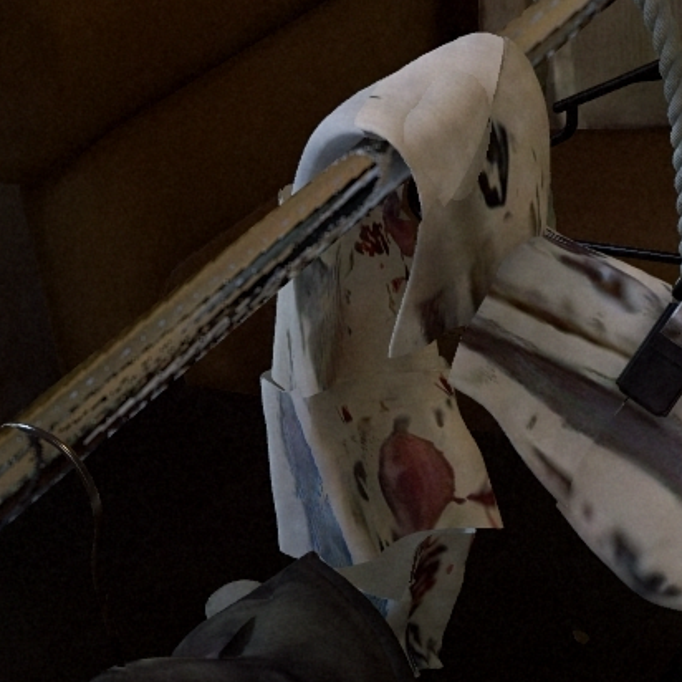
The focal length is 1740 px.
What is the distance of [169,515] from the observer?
119.7 cm

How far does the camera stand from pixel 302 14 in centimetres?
177.0

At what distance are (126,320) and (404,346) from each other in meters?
0.98

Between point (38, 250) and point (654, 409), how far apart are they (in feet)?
3.51

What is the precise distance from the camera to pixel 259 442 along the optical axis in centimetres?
126.4

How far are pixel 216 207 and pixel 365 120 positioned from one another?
1.02 meters

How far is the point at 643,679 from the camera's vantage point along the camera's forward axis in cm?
101.6

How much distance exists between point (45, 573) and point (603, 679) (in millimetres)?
390

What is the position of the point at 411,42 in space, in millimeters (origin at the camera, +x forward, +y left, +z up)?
(1884, -76, 321)

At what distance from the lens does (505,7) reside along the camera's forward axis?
170.0cm

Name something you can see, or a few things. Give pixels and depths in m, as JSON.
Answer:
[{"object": "white rope", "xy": [654, 12], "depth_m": 0.757}, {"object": "patterned cloth", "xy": [353, 330], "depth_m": 0.728}]

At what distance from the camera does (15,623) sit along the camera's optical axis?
111.3 cm

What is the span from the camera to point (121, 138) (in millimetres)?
1558

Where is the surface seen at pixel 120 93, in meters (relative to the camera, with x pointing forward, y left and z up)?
(1.533, 0.192, 0.215)

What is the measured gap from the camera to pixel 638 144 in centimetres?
165.5
